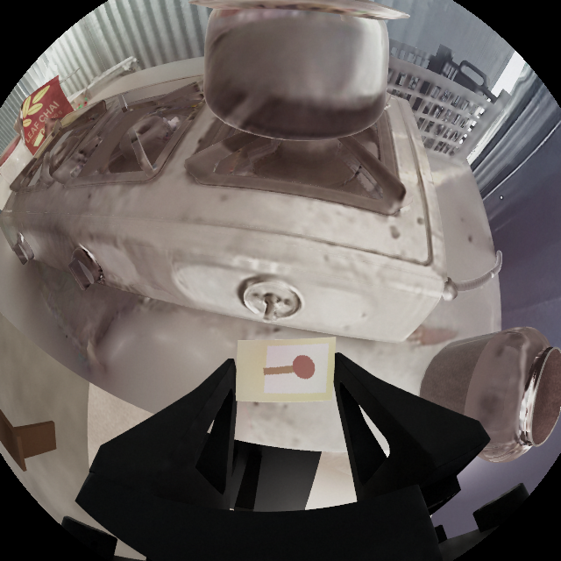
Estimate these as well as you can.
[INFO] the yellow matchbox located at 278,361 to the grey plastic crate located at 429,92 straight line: 478 mm.
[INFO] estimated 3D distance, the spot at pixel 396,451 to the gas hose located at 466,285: 216 mm.
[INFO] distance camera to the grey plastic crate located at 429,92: 240 mm.
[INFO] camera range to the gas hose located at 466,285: 178 mm.
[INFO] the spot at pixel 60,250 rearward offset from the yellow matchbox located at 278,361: 98 mm.
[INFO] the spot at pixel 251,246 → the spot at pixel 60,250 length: 273 mm.
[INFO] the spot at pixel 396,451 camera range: 41 mm.
